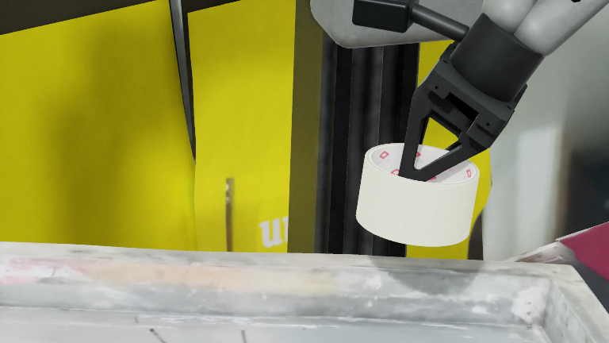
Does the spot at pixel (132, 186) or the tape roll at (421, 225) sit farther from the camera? the spot at pixel (132, 186)
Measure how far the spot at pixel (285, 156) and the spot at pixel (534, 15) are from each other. about 4 feet
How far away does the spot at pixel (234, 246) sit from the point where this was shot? about 8 feet
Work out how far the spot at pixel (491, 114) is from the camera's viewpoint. about 4 feet
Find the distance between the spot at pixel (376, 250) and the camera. about 6 feet
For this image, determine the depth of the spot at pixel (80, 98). about 8 feet
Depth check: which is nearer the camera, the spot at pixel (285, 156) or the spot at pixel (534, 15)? the spot at pixel (534, 15)
